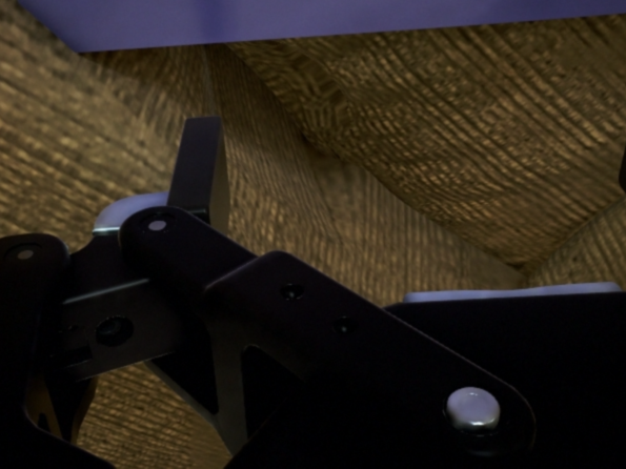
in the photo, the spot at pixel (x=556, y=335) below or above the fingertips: below
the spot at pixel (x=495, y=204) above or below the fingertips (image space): below
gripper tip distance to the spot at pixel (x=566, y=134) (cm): 7
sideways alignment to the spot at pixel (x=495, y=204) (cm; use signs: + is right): 4
